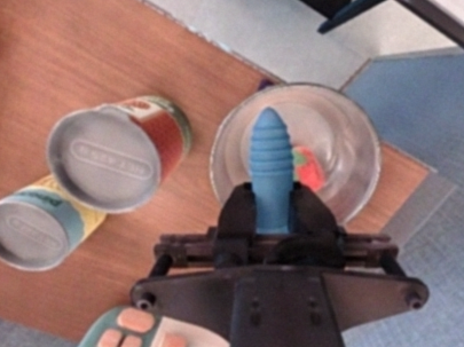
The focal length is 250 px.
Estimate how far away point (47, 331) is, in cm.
30.2
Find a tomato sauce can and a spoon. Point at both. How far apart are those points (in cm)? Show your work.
Tomato sauce can: pixel (132, 141), depth ≈ 14.8 cm
Spoon: pixel (270, 218), depth ≈ 13.1 cm
Offset in the image plane ≈ 9.3 cm
Depth offset = 14.8 - 13.1 = 1.7 cm
Straight-line distance = √(offset in the image plane² + depth offset²) = √(9.3² + 1.7²) = 9.5 cm
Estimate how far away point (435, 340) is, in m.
0.23
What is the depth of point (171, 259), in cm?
9.9
